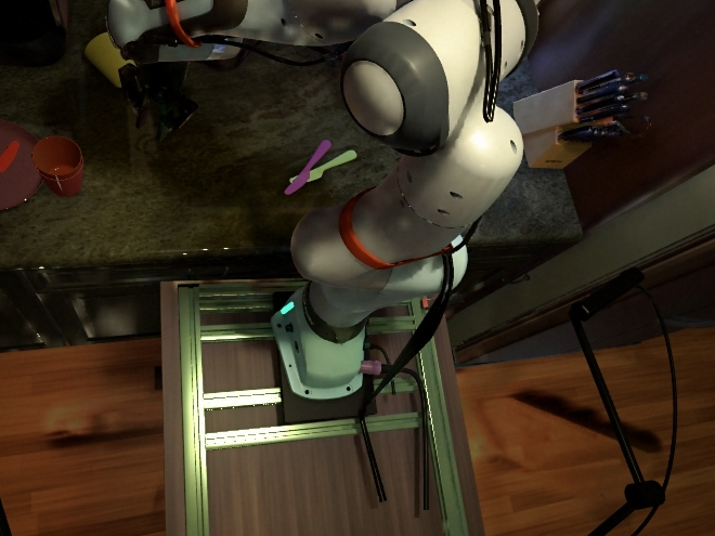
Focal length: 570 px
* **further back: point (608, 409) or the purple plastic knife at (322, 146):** The purple plastic knife at (322, 146).
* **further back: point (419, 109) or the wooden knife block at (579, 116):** The wooden knife block at (579, 116).
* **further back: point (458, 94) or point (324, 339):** Point (324, 339).
